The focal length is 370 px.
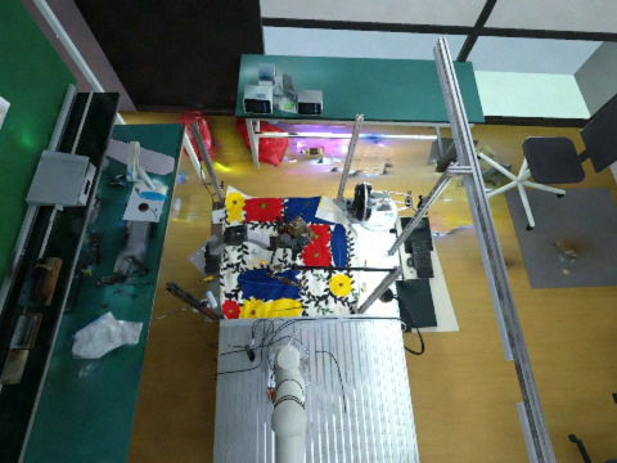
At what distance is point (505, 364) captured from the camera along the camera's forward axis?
2.833 meters

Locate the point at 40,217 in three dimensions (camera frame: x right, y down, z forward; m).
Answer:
(-1.487, -0.075, 2.044)

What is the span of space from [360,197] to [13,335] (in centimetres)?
191.5

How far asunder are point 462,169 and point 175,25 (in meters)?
2.450

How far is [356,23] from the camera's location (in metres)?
2.719

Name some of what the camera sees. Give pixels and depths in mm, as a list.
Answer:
- rotary phone (296, 229): 2251 mm
- thick black ring (364, 196): 2215 mm
- crumpled white sheet (115, 331): 2117 mm
- grey rectangular block (68, 176): 2043 mm
- small brownish block (16, 368): 1717 mm
- laptop (420, 295): 2237 mm

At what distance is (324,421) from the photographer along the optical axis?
191.2 centimetres

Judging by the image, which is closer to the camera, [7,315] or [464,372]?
[7,315]

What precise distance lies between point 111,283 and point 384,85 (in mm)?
2411

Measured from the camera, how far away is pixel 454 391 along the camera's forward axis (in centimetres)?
274.8

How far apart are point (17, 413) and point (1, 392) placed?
5.05 inches

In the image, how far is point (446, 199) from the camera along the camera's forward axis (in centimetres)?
337.3

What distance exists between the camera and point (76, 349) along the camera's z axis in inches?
81.91

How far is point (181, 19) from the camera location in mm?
2723

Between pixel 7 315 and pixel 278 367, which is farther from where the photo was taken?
pixel 7 315

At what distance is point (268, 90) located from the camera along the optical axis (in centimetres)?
274.0

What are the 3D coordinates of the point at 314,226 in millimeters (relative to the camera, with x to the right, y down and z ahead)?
(41, -30, 2409)

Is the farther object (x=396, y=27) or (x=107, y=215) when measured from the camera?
(x=396, y=27)
